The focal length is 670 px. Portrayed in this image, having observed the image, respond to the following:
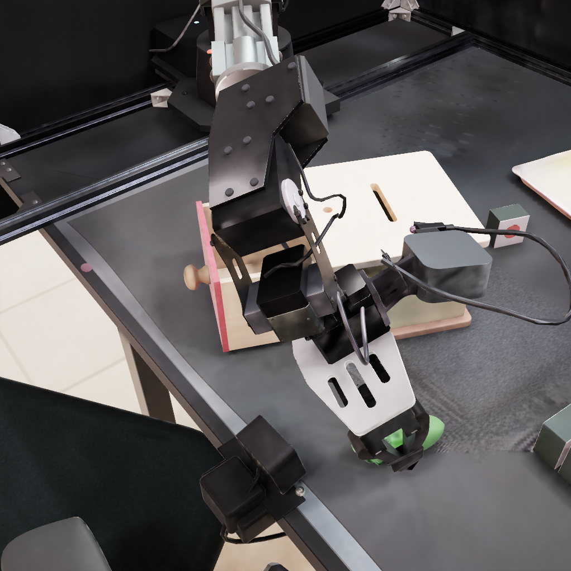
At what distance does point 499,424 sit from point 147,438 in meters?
0.437

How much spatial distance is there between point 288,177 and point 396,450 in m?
0.221

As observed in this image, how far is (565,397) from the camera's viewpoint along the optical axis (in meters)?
0.585

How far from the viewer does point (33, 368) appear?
1.617 m

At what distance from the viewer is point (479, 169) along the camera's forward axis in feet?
2.770

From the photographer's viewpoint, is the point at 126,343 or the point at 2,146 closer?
the point at 2,146

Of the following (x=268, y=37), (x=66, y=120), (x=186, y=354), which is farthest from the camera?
(x=66, y=120)

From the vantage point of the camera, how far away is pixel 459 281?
42.1 cm

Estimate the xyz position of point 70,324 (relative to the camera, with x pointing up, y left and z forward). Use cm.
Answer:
(-9.9, 55.1, 172.3)

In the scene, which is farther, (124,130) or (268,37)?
(124,130)

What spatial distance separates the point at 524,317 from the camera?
0.401m

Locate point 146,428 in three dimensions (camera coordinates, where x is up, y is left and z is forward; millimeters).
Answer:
(-176, 171, 831)

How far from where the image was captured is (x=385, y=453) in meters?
0.457

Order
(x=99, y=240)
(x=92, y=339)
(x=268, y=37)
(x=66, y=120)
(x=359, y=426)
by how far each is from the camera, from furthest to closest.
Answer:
(x=92, y=339), (x=66, y=120), (x=99, y=240), (x=268, y=37), (x=359, y=426)

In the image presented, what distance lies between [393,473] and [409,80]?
2.218 ft

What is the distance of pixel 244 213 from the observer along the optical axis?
1.233ft

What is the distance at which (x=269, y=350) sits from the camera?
63.3cm

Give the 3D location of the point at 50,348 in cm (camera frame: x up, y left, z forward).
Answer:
(-15.5, 58.2, 166.4)

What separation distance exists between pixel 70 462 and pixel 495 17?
914mm

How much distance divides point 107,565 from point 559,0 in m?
0.945

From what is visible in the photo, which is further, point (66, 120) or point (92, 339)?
point (92, 339)

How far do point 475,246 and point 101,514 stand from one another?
1.745 feet

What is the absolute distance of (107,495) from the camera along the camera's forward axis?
30.15 inches
